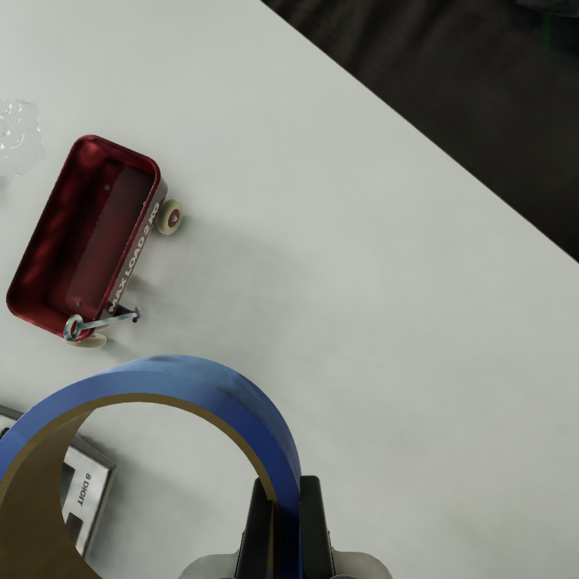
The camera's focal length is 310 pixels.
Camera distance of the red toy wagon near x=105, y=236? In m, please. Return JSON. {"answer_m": 0.174}
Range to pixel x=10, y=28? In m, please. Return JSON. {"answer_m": 0.204}
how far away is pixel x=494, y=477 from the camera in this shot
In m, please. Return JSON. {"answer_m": 0.185}
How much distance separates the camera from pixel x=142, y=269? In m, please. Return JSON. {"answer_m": 0.197}
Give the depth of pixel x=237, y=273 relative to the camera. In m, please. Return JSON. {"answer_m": 0.194}
